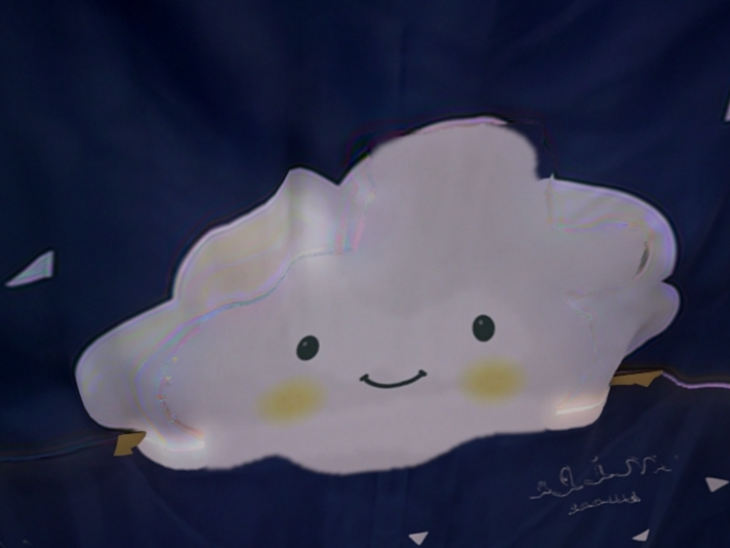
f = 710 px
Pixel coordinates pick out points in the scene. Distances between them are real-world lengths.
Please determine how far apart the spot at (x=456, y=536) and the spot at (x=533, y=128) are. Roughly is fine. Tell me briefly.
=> I'd say 45 cm.
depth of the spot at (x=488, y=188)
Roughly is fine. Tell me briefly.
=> Depth: 46 cm.
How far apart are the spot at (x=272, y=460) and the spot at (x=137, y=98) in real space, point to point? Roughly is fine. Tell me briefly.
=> It comes to 33 cm.
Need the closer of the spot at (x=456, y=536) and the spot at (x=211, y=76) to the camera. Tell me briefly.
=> That's the spot at (x=211, y=76).
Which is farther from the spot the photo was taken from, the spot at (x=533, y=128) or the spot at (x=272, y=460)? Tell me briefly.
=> The spot at (x=272, y=460) is farther.
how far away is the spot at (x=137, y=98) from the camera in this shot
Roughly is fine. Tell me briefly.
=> Around 37 cm.
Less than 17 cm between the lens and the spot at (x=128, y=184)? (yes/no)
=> no
